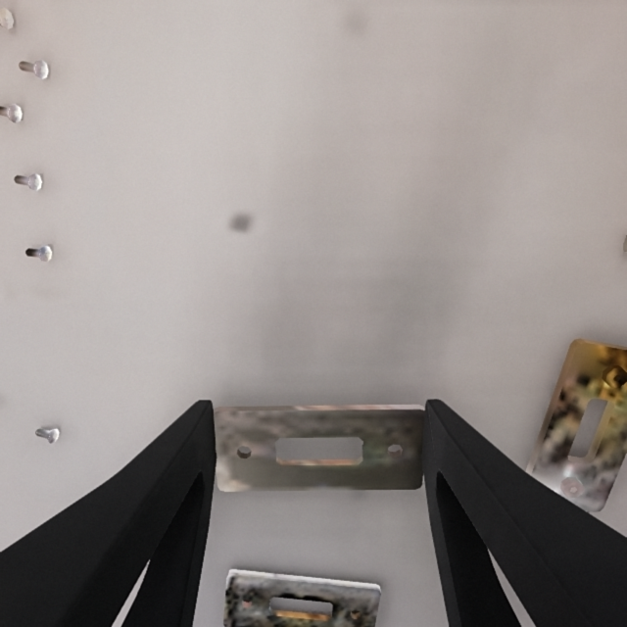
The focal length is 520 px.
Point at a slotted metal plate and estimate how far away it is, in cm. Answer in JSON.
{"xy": [253, 467], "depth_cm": 11.5}
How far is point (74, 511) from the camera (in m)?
0.067
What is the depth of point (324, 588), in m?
0.154
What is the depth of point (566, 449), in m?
0.138
